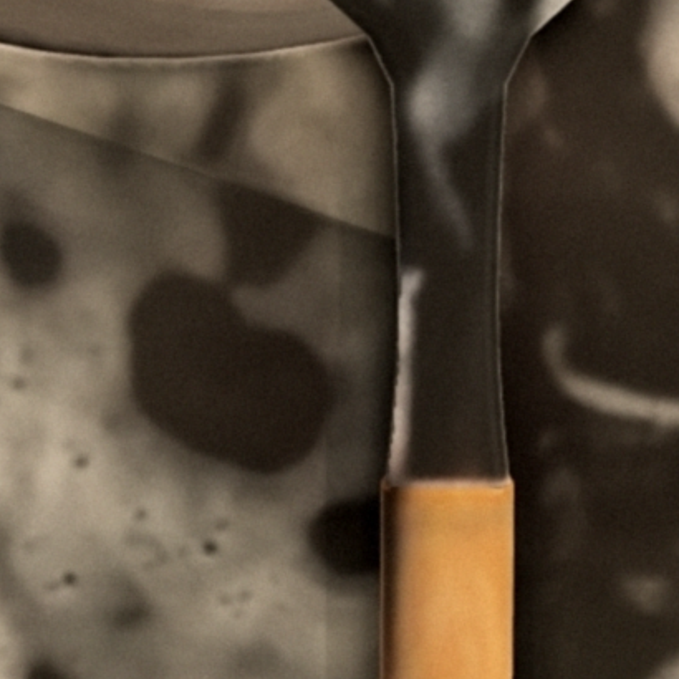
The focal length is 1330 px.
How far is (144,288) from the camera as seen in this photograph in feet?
0.601

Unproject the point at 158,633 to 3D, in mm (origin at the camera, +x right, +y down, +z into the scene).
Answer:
(-27, 43, 193)

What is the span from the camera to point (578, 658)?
19.0 centimetres

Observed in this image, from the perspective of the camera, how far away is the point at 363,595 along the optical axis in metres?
0.190

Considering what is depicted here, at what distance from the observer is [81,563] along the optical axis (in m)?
0.192

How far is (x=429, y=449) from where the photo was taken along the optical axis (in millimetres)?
173

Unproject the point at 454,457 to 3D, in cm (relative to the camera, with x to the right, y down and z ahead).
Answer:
(1.5, 1.6, 17.3)

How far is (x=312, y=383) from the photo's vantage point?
18.4cm

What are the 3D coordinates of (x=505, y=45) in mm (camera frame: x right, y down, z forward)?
(20, -35, 164)

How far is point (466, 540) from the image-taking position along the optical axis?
0.174 m

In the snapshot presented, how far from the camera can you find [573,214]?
17.7 cm

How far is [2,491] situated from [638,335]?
0.092 metres

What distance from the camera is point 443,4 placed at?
0.164 metres
